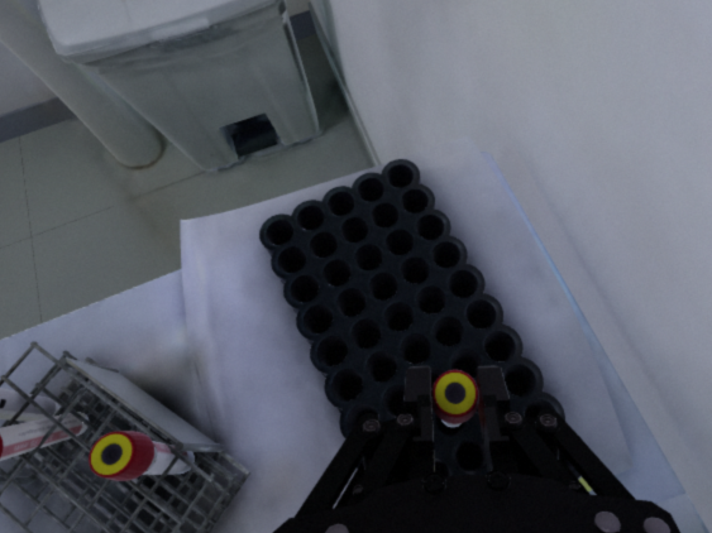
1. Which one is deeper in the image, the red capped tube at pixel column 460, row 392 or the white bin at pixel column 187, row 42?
the white bin
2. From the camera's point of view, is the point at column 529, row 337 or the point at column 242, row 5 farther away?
the point at column 242, row 5
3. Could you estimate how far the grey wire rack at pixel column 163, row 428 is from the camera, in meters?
0.234 m
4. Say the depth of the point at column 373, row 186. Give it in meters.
0.288 m
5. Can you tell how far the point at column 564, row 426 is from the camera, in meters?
0.141 m
